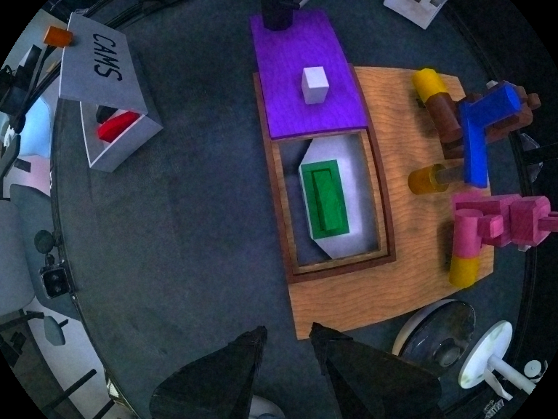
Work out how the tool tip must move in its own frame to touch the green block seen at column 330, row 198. Looks like 34 mm to the right, 69 mm up and 63 mm forward.
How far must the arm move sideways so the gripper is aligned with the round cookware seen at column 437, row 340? About 156 mm to the right, I think.
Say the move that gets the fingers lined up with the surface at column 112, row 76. Roughly 161 mm to the left and 189 mm up.
